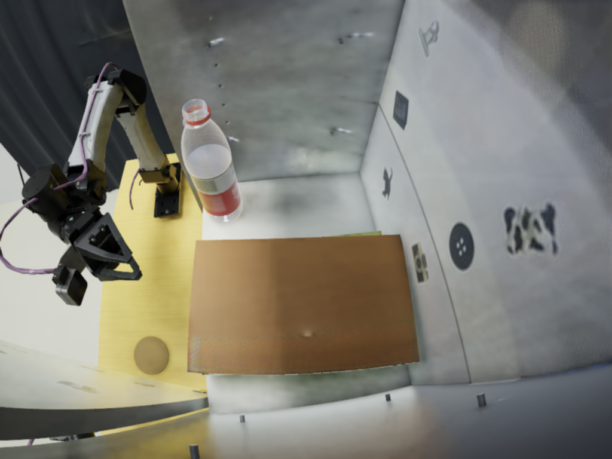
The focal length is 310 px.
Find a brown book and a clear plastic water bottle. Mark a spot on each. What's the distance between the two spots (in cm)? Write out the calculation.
Brown book: pixel (310, 329), depth ~ 33.3 cm
Clear plastic water bottle: pixel (216, 190), depth ~ 39.6 cm
Gap across the image ~ 20.5 cm
Depth gap = 39.6 - 33.3 = 6.3 cm
Total distance = sqrt(gap across the image**2 + depth gap**2) = sqrt(20.5**2 + 6.3**2) = 21.4 cm
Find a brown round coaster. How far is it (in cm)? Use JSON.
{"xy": [156, 354], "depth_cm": 67.0}
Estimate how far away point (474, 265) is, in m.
0.231
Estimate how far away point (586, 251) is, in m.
0.117
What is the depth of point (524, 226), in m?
0.169
